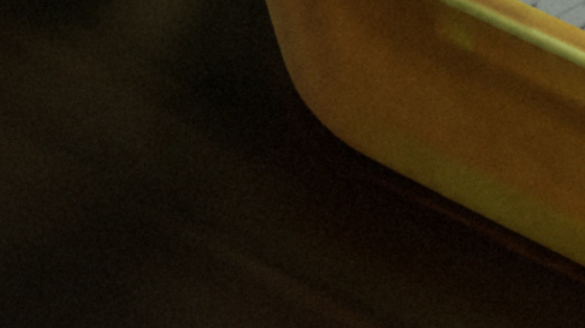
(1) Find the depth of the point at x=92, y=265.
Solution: 57.7 centimetres
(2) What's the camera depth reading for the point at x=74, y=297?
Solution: 57.2 centimetres
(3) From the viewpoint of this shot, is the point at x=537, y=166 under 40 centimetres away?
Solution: no
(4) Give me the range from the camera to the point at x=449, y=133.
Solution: 55.8 centimetres
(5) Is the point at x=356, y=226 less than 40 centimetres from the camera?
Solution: no
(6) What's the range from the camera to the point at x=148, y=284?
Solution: 57.3 centimetres
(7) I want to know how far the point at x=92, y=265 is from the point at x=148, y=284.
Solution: 1.1 centimetres
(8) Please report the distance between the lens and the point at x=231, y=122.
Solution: 59.9 centimetres
